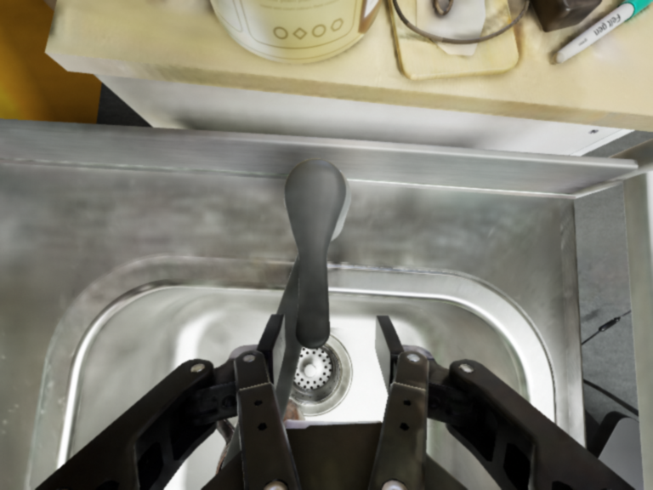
Range to the tap lever seen at 308,220, in meters?
0.167 m.

I need to know if the dark cable seen at 521,14 is closer than 0.11 m to the camera.
No.

I'm trying to tell which is farther from the camera, the surface at 513,307 or the surface at 245,371.
The surface at 513,307.

Which is further into the scene, the surface at 174,394 or the surface at 279,183?
The surface at 279,183.

